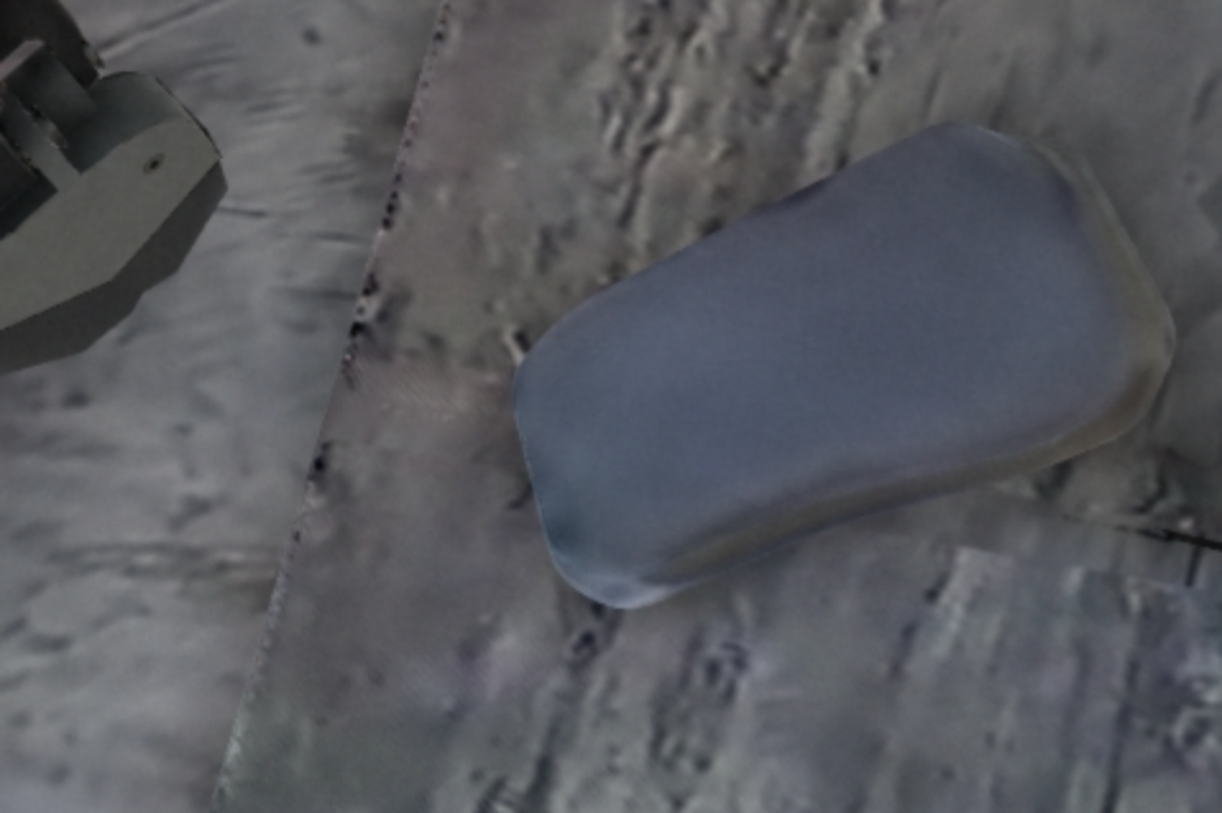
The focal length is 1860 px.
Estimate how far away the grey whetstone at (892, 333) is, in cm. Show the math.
Actual size: about 12.3 cm
Endpoints: (532, 478), (1129, 239)
Apparent size = sqrt((1129 - 532)^2 + (478 - 239)^2) = 643 px
Distance from the camera = focal length * actual size / apparent size = 1860 * 12.3 / 643 = 35.6 cm
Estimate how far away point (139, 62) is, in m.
0.473
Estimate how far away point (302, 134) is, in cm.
46.0
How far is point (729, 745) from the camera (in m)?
0.375
